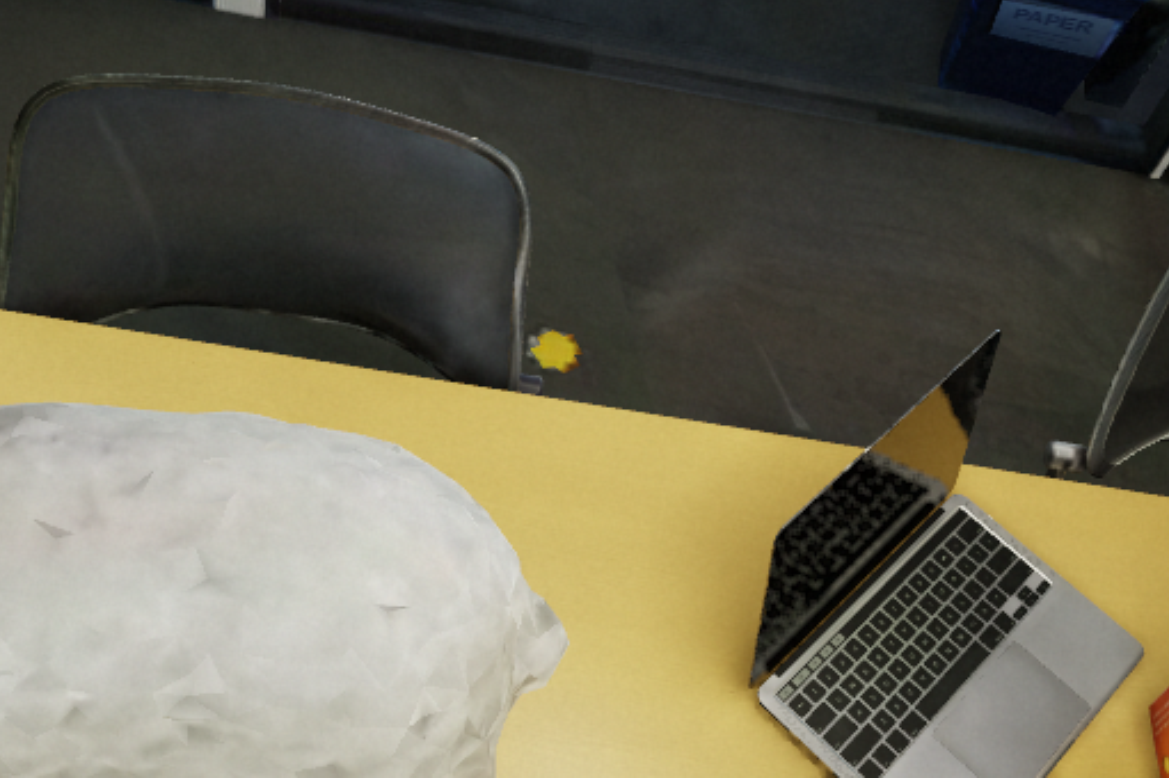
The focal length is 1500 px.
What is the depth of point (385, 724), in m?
0.79
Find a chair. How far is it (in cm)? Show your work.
Location: (145, 223)
Endpoints: (6, 176), (530, 259)
Span in pixels = √((530 − 6)² + (259 − 176)²) = 531 px
Real span ≈ 47.2 cm
Distance = focal length × real span ÷ span in pixels = 1500 × 47.2 ÷ 531 = 133.3 cm
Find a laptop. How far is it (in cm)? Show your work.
Location: (996, 628)
Endpoints: (859, 588), (1052, 770)
Span in pixels = √((1052 − 859)² + (770 − 588)²) = 265 px
Real span ≈ 21.2 cm
Distance = focal length × real span ÷ span in pixels = 1500 × 21.2 ÷ 265 = 120.0 cm
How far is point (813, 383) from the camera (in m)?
2.72
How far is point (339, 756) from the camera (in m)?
0.79
